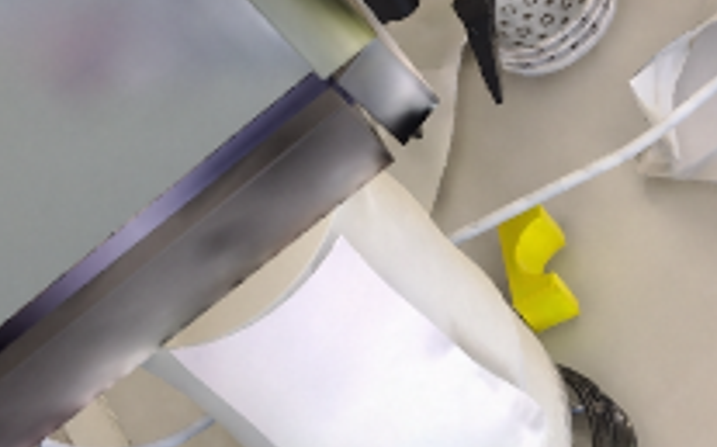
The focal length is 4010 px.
[INFO] 3D dist the yellow arch block located at x=542, y=306 to point x=199, y=424: 24 cm
[INFO] the yellow arch block located at x=542, y=306 z distance from camera: 229 cm
[INFO] true distance point x=562, y=438 to point x=663, y=254: 16 cm
[INFO] sensor-to-point x=413, y=292 distance: 204 cm
[INFO] point x=635, y=22 z distance from camera: 239 cm
[INFO] estimated depth of point x=663, y=254: 229 cm
